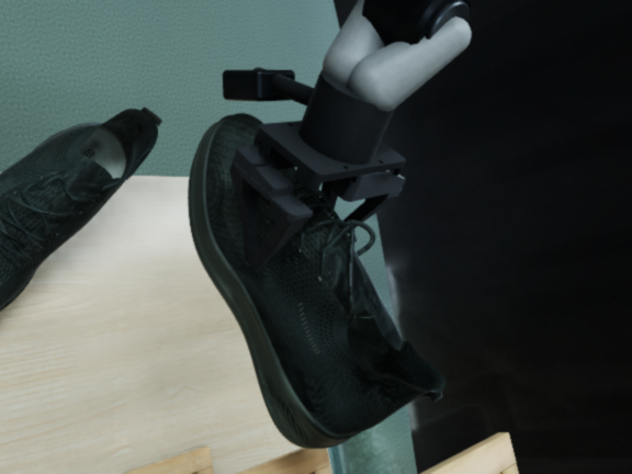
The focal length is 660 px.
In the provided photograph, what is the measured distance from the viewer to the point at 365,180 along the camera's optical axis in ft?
1.52

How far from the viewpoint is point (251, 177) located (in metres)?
0.44

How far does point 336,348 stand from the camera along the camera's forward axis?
480mm

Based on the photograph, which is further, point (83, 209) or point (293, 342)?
point (83, 209)

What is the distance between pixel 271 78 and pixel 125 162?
27.3 cm

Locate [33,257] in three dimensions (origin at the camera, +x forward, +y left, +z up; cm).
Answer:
(57.6, 25.0, -1.8)

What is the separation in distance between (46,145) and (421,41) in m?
0.38

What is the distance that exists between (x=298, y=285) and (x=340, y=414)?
100 mm

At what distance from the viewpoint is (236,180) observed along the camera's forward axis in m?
0.46

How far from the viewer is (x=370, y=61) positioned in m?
0.42

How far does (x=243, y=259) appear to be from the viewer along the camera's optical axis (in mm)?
493

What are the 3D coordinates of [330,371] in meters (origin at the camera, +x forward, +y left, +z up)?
(0.481, -0.011, -0.098)

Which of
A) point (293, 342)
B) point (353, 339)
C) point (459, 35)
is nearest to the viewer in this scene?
point (459, 35)

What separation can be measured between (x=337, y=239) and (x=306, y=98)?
0.10m

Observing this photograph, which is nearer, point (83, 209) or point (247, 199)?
point (247, 199)

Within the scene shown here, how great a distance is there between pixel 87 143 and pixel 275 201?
330 mm

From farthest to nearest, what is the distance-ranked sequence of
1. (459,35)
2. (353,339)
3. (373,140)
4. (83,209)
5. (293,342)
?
1. (83,209)
2. (353,339)
3. (293,342)
4. (373,140)
5. (459,35)

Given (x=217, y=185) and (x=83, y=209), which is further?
(x=83, y=209)

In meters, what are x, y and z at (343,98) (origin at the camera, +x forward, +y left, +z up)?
(0.425, -0.018, 0.090)

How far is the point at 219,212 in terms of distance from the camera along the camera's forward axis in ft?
1.64

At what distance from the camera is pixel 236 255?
1.622 ft

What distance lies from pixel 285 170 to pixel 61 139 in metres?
0.23

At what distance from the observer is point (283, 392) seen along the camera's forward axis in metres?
0.50
